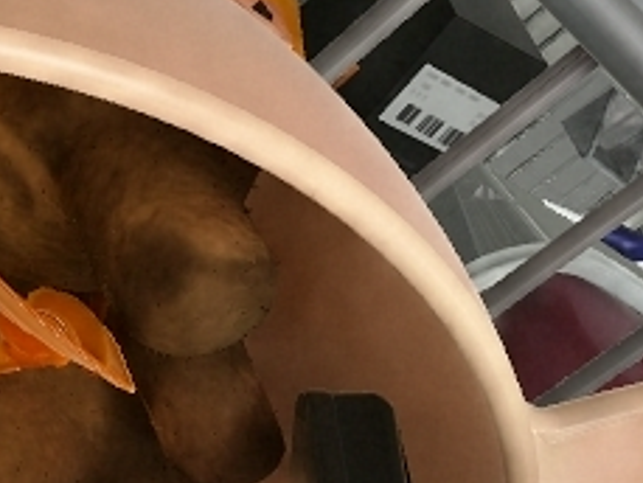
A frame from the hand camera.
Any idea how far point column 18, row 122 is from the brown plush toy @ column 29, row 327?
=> Approx. 1.8 cm
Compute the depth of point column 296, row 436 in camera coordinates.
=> Approx. 12.4 cm
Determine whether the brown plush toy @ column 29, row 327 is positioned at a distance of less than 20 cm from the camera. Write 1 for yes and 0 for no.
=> 1
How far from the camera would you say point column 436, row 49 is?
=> Approx. 72.5 cm
